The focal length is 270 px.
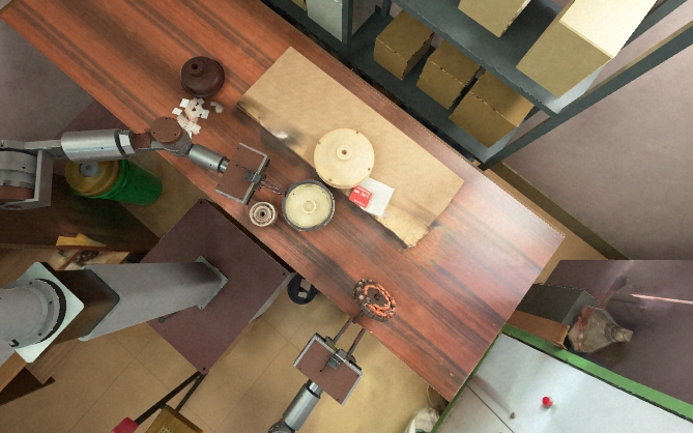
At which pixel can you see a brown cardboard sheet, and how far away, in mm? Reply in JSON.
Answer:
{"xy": [420, 179], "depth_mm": 836}

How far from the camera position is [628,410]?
2.341ft

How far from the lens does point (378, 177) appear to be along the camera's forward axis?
2.737ft

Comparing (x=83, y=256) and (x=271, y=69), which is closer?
(x=271, y=69)

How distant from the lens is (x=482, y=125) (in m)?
1.101

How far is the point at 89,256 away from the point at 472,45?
175.0 cm

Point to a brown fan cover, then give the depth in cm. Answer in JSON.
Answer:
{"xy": [196, 70], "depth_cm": 81.7}

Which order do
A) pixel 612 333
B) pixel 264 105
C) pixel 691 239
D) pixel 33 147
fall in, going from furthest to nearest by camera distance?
pixel 691 239
pixel 612 333
pixel 264 105
pixel 33 147

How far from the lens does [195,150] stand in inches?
27.97

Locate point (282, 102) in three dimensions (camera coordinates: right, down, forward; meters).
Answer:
(-0.212, -0.373, 0.866)

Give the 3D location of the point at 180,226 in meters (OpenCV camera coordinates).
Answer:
(-0.797, 0.046, 1.268)

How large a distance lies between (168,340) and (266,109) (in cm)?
110.5

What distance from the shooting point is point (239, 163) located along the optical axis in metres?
0.733

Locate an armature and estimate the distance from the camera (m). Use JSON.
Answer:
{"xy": [376, 299], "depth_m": 0.713}

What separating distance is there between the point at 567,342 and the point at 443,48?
136.0 centimetres

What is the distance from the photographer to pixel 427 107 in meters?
1.210

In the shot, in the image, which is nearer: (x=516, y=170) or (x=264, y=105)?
(x=264, y=105)

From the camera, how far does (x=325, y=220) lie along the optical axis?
77.2 cm

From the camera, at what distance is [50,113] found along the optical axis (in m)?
1.198

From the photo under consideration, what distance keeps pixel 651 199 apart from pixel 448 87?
1.005m

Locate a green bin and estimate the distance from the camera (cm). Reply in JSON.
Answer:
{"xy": [143, 188], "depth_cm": 144.6}

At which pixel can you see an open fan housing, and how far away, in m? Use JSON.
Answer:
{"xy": [306, 207], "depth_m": 0.815}
